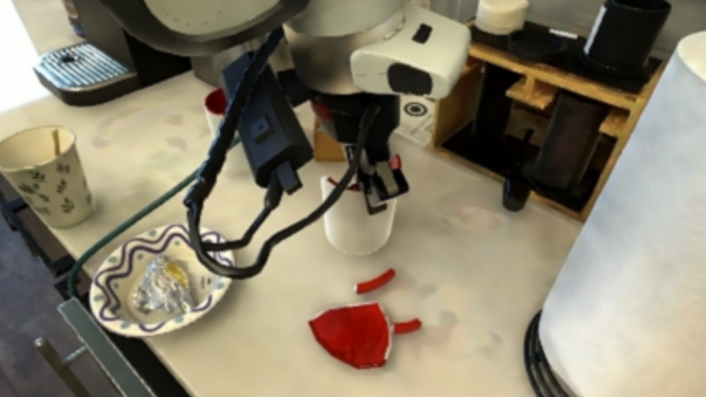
* **the large red mug shard seen at (x=364, y=338) width (real) (inches):** 3
* **foreground pick, the patterned paper cup seen at (x=23, y=164) vs the large red mug shard seen at (x=364, y=338):** large red mug shard
* **the small round container seen at (x=498, y=9) camera distance (inches):** 23
